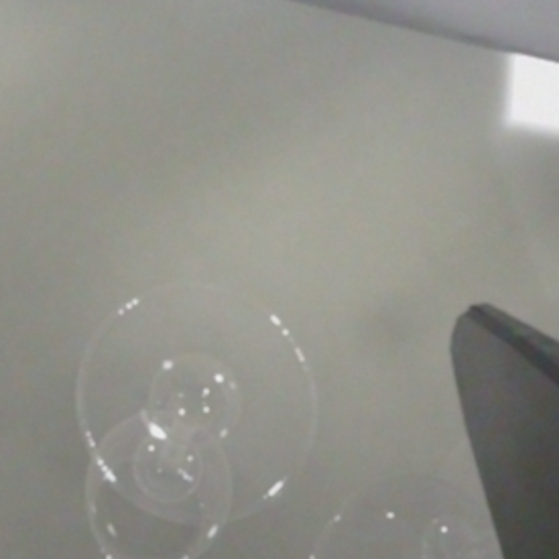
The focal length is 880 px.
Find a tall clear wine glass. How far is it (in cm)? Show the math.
Position in the image: (236, 389)
Edges: (83, 436), (317, 415)
Size in pixels = sqrt((317 - 83)^2 + (436 - 415)^2) = 235 px
Physical size: about 5.4 cm
Distance from the camera = focal length * physical size / size in pixels = 880 * 5.4 / 235 = 20.2 cm
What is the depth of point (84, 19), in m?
0.499
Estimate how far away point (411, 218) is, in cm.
44.9
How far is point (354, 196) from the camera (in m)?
0.453
